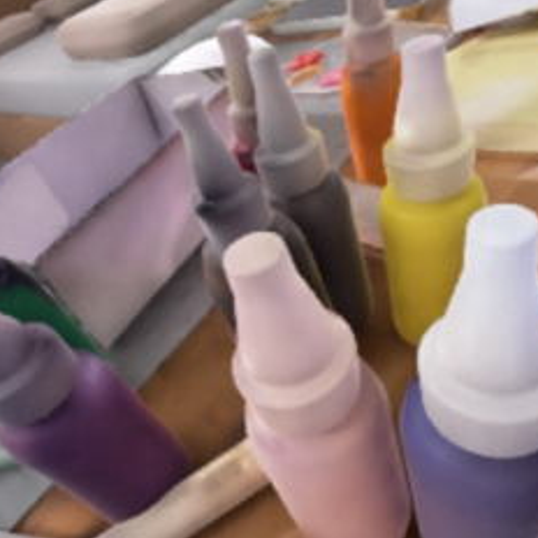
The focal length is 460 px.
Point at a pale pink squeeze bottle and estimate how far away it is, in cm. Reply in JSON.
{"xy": [314, 481], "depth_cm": 9.2}
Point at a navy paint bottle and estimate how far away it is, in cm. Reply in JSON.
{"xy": [457, 518], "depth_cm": 8.4}
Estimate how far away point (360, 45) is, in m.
0.18
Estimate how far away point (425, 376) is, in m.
0.07
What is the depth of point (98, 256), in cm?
19.4
